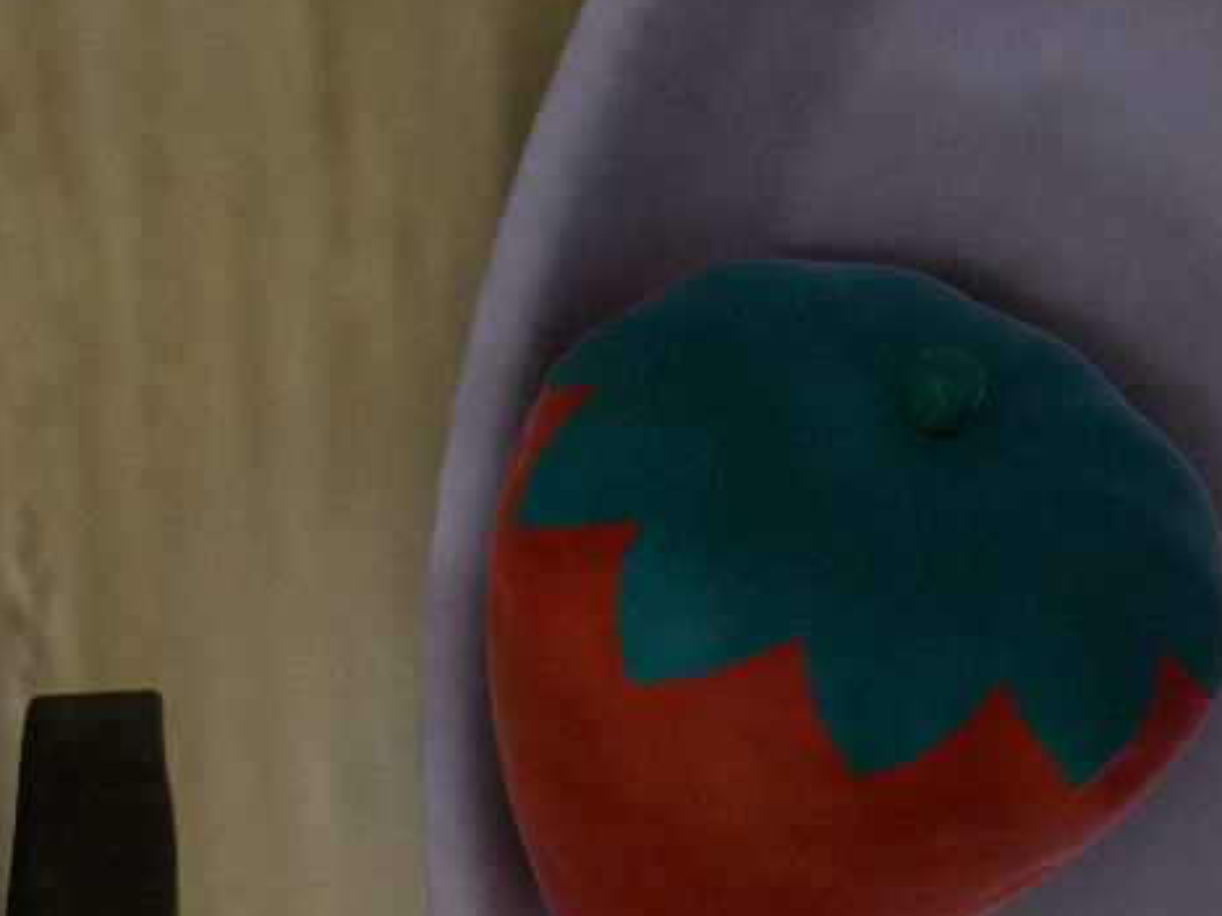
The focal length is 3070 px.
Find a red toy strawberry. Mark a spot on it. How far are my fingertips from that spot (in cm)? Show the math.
Where the fingertips would meet: pixel (731, 809), depth ≈ 17.2 cm
Red toy strawberry: pixel (807, 781), depth ≈ 17.5 cm
Forward = object depth - fingertip depth = 17.5 - 17.2 = 0.3 cm
Right of the fingertips ≈ 0.5 cm
Down from the fingertips ≈ -0.1 cm
Straight-line distance = sqrt(forward^2 + right^2 + down^2) = sqrt(0.3^2 + 0.5^2 + (-0.1)^2) = 0.6 cm
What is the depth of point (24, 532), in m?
0.238
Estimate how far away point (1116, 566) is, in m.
0.178
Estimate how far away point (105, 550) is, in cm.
23.6
